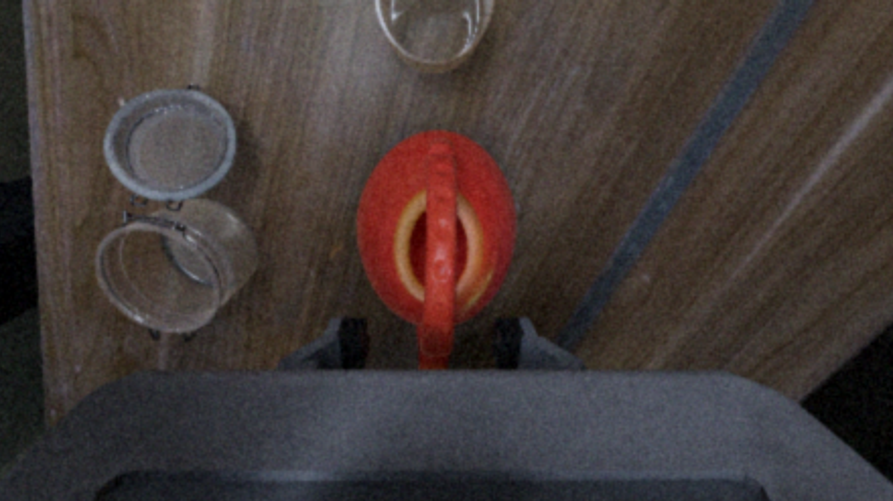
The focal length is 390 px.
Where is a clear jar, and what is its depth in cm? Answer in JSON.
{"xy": [189, 284], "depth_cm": 33.8}
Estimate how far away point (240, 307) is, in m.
0.36
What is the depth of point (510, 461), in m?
0.09
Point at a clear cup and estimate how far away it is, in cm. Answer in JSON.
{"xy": [394, 9], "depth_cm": 25.5}
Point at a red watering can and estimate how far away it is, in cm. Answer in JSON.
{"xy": [447, 258], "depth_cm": 18.5}
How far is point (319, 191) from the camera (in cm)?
31.1
